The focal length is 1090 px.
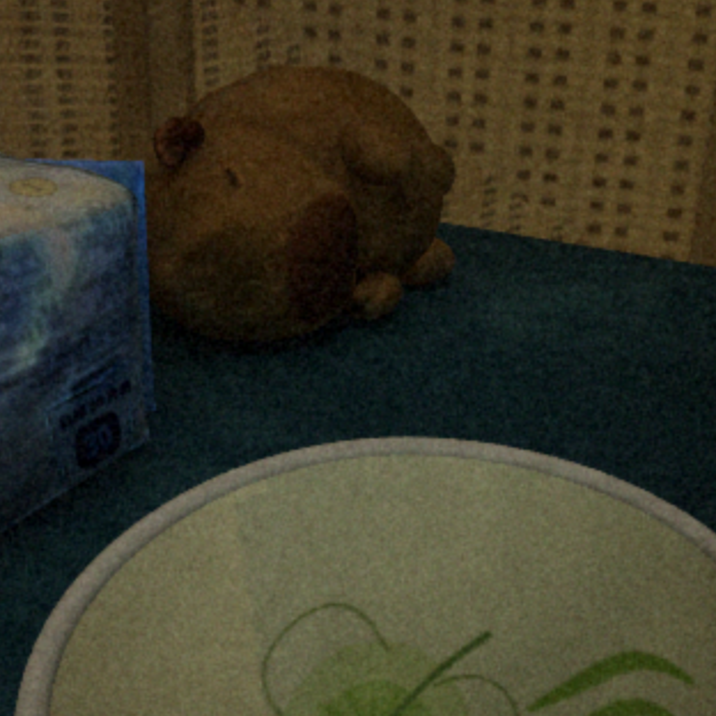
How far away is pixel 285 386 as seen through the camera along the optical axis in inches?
19.15

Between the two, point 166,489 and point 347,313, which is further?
point 347,313

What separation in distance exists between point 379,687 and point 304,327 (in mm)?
381

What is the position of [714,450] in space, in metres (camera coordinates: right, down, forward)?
(0.149, 0.039, 0.438)

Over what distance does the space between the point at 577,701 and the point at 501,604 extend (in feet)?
0.052

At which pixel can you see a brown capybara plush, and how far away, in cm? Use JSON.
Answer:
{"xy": [343, 168], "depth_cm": 53.4}

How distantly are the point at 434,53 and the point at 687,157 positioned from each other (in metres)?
0.216

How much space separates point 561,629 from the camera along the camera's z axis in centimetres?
13.4

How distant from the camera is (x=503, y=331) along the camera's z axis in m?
0.569

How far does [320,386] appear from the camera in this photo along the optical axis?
19.21 inches

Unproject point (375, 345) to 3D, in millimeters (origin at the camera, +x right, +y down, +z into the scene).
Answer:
(9, -6, 541)

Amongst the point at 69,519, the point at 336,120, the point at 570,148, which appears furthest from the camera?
the point at 570,148

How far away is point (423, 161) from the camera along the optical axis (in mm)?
593

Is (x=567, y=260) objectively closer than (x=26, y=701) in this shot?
No

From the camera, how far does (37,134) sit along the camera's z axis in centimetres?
94.7

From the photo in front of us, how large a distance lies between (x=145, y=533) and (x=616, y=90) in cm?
78.3

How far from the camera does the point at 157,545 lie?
0.390 feet

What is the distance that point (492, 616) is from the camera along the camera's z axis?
5.43 inches
